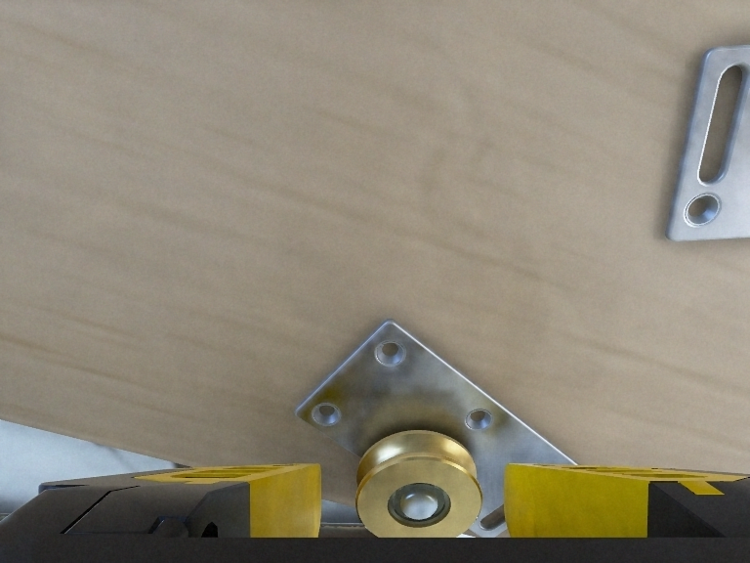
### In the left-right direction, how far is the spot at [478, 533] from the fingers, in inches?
Right 0.8 inches

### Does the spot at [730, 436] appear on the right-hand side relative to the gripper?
Yes

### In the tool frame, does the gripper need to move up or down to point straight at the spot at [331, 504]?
Down

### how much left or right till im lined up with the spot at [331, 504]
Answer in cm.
Left 2.4 centimeters

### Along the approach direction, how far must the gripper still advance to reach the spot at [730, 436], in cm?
Roughly 0.7 centimeters

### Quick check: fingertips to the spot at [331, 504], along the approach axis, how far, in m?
Roughly 0.042 meters

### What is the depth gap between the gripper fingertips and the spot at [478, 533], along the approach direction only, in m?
Roughly 0.018 meters

